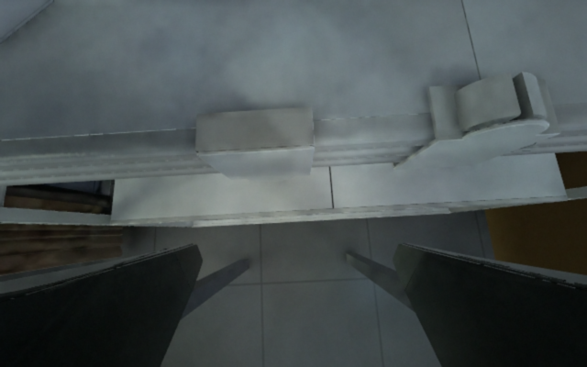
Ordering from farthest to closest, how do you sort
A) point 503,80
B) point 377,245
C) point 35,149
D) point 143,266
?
1. point 377,245
2. point 35,149
3. point 503,80
4. point 143,266

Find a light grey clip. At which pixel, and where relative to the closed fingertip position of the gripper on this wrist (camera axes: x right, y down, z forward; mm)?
(233, 136), offset (-32, -48, 19)

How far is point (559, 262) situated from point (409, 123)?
4.670 feet

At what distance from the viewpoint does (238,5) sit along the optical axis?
0.140m

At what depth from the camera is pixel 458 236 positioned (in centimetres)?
134.1

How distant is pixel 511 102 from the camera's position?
103 mm

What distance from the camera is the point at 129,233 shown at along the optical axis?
1405 mm

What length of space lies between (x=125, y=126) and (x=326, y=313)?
140.9 cm

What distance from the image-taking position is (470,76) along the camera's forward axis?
0.126 metres

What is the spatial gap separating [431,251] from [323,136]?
7.2 centimetres

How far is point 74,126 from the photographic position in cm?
12.7

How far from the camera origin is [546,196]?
2.374 feet

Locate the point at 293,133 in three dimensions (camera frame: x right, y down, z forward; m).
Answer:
(0.000, -0.025, 0.116)

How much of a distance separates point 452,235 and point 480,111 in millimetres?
1530

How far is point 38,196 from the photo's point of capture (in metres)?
1.054

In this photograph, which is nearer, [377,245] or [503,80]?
[503,80]

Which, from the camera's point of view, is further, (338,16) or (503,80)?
(338,16)

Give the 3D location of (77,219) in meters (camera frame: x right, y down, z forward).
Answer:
(-0.578, 0.097, 0.617)
